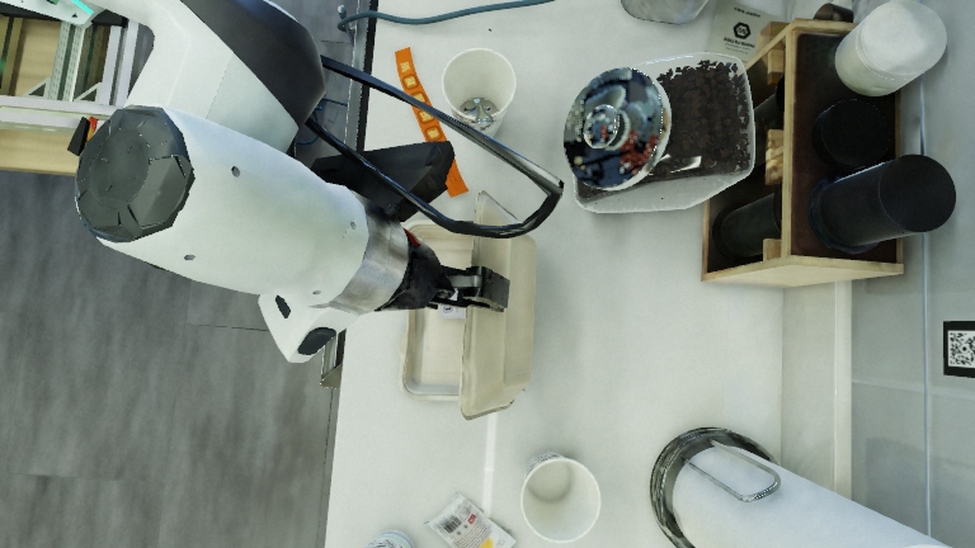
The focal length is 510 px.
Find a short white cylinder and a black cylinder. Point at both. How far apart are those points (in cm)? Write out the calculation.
Short white cylinder: pixel (891, 27), depth ≈ 48.8 cm
Black cylinder: pixel (895, 195), depth ≈ 43.5 cm
Difference in the image plane ≈ 17.3 cm
Depth difference = 48.8 - 43.5 = 5.3 cm
Distance = √(difference in the image plane² + depth difference²) = √(17.3² + 5.3²) = 18.1 cm
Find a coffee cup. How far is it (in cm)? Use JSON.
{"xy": [569, 501], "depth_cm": 63.5}
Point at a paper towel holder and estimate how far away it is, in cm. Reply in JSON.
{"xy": [668, 459], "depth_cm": 65.6}
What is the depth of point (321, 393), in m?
1.52
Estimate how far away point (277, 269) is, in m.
0.29
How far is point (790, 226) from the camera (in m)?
0.52
